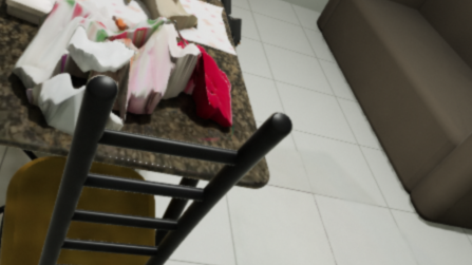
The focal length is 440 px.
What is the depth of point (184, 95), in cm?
95.1
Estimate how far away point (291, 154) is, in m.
2.23
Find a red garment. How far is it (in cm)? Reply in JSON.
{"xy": [212, 89], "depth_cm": 91.7}
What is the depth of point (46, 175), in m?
1.01
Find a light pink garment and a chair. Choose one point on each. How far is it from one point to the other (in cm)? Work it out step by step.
Light pink garment: at (161, 69), depth: about 83.4 cm
Chair: at (83, 225), depth: about 94.6 cm
Gap across the image: about 36.8 cm
Depth gap = 94.6 - 83.4 = 11.2 cm
Total distance = sqrt(gap across the image^2 + depth gap^2) = sqrt(36.8^2 + 11.2^2) = 38.5 cm
